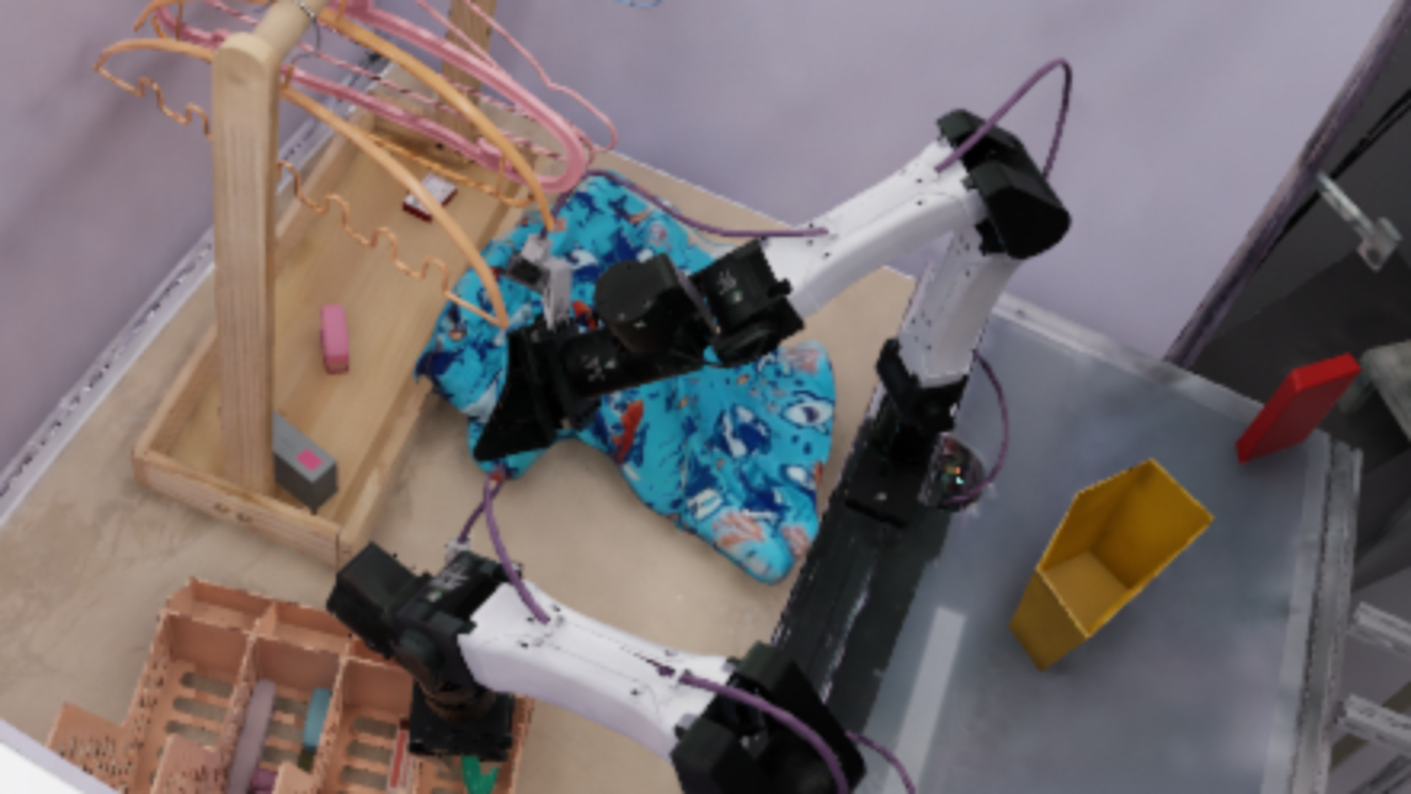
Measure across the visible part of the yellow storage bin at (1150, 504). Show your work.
Actual span ~ 22.6 cm
Opposite edges: (1014, 636), (1173, 477)
Span in the image = sqrt((1173 - 1014)**2 + (636 - 477)**2) = 225 px
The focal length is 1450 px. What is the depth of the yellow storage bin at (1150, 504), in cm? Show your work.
Distance = focal length * actual span / span in the image = 1450 * 22.6 / 225 = 145.6 cm
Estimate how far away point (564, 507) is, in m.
1.410
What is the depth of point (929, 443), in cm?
145.5
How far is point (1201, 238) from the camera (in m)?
1.527
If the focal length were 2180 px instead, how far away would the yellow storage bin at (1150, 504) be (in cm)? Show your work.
Distance = focal length * actual span / span in the image = 2180 * 22.6 / 225 = 219.0 cm
